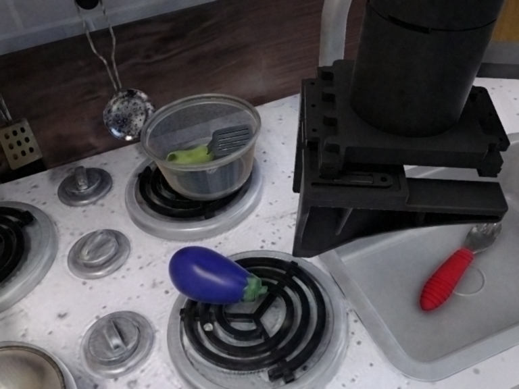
**If you measured from the camera, would the clear container or the purple eggplant be closer? Return JSON.**
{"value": "purple eggplant"}

**From the camera, how far is the hanging slotted spatula @ (25, 145), in cm? Return JSON.**
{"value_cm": 44.7}

**Work out how far the hanging silver skimmer is from the camera's viewpoint. (Unit: cm) Return JSON.**
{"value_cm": 45.8}

**Quick one: is the purple eggplant under 2cm wide? Return JSON.**
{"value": false}

**longest dimension the purple eggplant
(Unit: cm) Return JSON.**
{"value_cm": 6.7}

